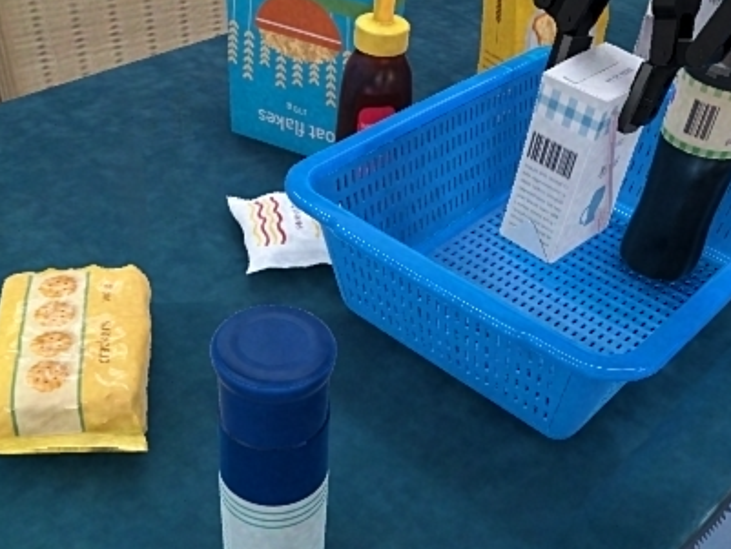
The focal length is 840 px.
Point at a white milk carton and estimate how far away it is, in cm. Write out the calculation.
Location: (571, 161)
Edges: (548, 262), (608, 43)
Apparent size = √((608 - 548)² + (262 - 43)²) = 227 px
True size ≈ 12.5 cm
Depth = focal length · true size / apparent size = 840 · 12.5 / 227 = 46.3 cm
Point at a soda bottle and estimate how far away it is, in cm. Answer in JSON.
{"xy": [689, 135], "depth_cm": 57.5}
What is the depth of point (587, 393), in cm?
48.0
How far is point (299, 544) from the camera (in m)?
0.39
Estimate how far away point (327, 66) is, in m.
0.70
